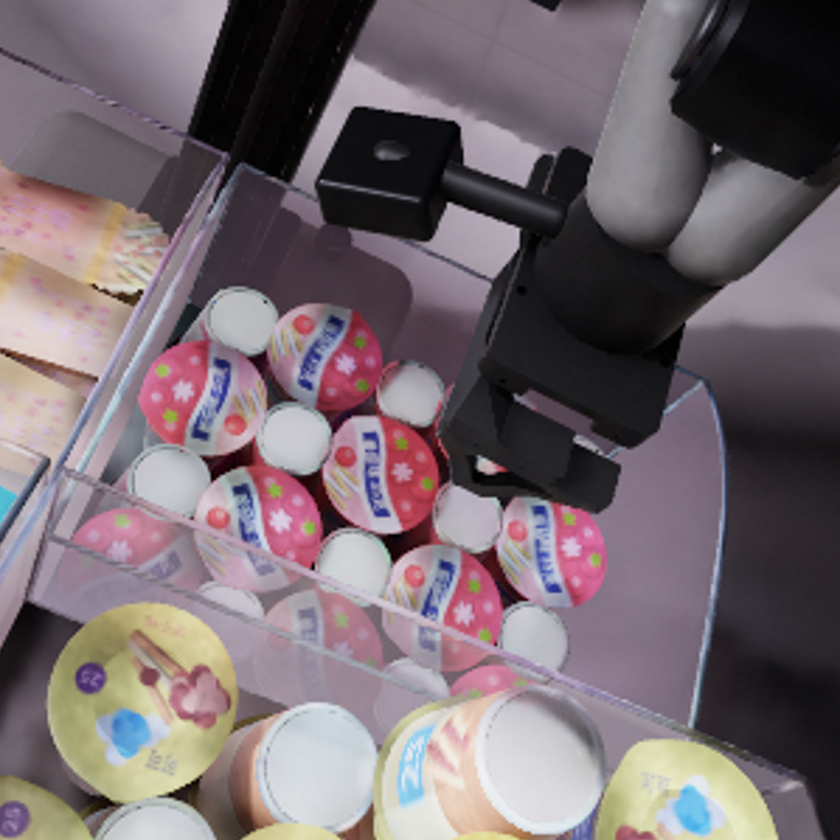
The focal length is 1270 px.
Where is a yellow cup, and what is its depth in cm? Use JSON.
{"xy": [161, 686], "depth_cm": 48.1}
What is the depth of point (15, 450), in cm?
42.4
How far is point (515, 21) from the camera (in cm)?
203.1
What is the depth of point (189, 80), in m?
1.755
